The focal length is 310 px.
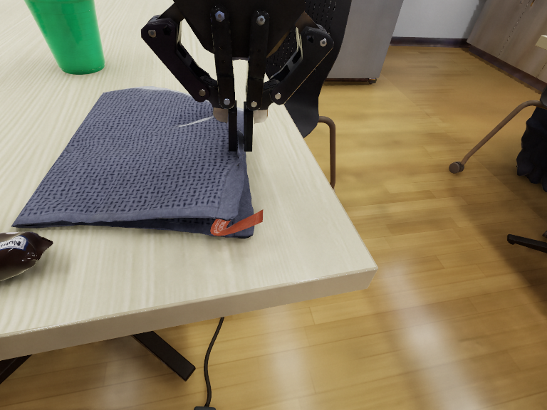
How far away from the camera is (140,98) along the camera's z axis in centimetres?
35.7

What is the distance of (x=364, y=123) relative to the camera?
5.996 ft

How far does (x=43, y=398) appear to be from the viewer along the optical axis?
0.73m

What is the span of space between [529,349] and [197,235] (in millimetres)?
1152

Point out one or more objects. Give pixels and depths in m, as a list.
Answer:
- dark gray towel (146,169): 0.259 m
- chair (455,169): 1.513 m

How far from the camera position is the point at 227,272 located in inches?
8.27

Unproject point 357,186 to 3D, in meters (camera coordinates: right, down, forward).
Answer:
(0.384, -0.087, 1.402)

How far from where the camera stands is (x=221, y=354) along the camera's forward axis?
838 millimetres

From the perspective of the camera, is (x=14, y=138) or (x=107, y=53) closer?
(x=14, y=138)

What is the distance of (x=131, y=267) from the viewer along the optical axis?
0.679 feet

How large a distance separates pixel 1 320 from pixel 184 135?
0.19m

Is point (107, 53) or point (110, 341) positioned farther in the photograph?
point (110, 341)

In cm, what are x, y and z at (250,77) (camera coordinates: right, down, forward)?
(-1.6, -9.0, 21.6)

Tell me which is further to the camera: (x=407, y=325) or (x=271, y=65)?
(x=271, y=65)

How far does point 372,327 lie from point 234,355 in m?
0.42

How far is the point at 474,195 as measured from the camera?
1.43 metres

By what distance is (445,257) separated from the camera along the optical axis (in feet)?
3.76

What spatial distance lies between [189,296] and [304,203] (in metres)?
0.12
